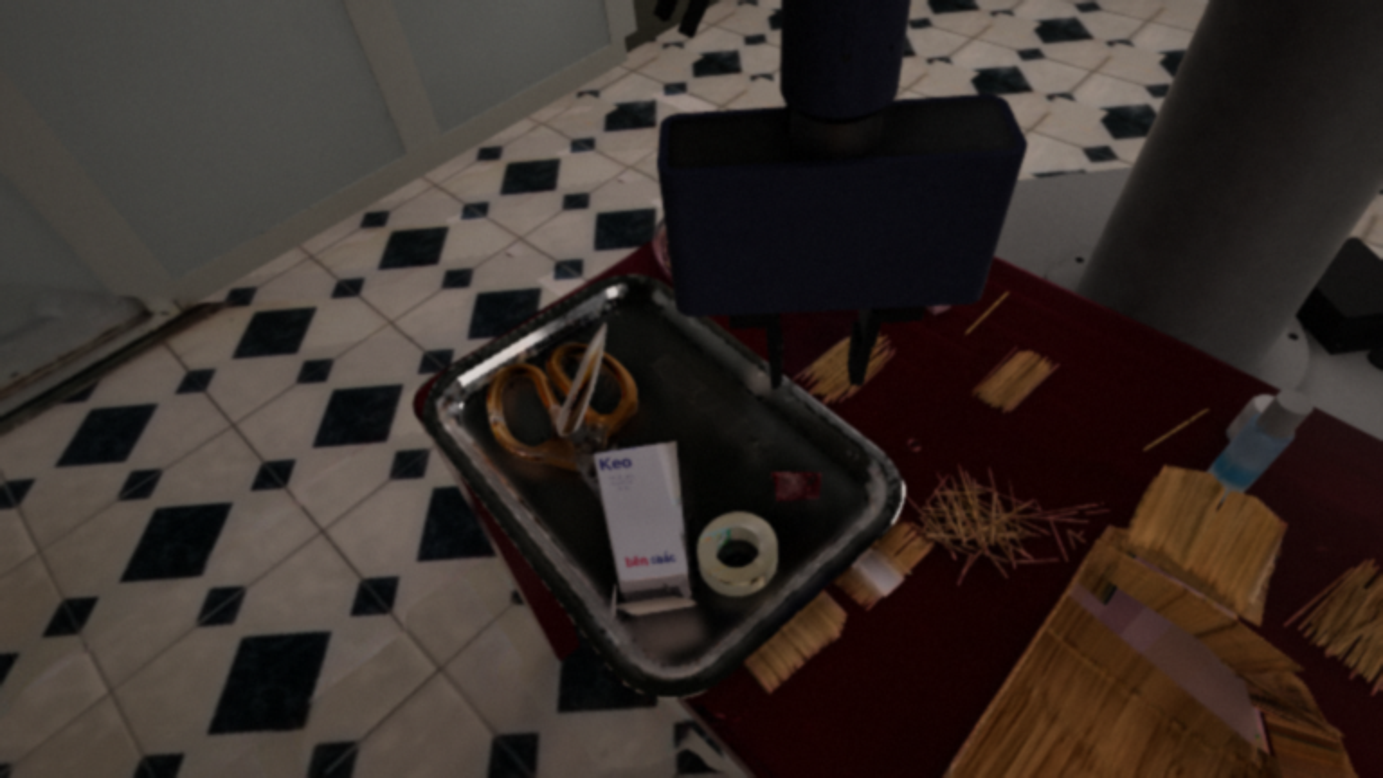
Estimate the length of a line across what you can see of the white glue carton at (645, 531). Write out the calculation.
True span ≈ 4.6 cm
Edges: (608, 536), (684, 526)
Span in the image = √((684 - 608)² + (536 - 526)²) = 77 px
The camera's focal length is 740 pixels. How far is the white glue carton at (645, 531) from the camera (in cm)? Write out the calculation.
Depth = focal length · true span / span in the image = 740 · 4.6 / 77 = 44.2 cm
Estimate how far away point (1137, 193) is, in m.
0.65
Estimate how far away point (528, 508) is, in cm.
48.8
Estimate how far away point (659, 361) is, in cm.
56.2
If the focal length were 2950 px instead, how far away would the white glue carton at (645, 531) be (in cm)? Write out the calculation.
Depth = focal length · true span / span in the image = 2950 · 4.6 / 77 = 176.2 cm
